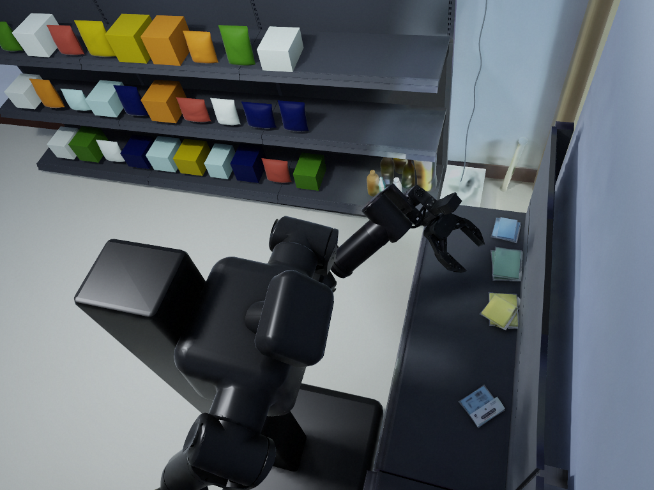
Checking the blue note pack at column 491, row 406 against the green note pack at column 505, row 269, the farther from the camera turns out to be the green note pack.
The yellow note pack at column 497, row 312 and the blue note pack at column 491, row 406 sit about twenty-seven centimetres from each other.
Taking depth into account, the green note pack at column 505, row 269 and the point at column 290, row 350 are ninety-five centimetres apart.
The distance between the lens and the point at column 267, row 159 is two hundred eighty-nine centimetres.
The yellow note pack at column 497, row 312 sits one hundred forty-six centimetres from the camera.
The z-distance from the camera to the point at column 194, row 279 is ninety-nine centimetres.
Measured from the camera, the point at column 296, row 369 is one hundred centimetres away.
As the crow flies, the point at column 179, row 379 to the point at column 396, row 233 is sixty-four centimetres.
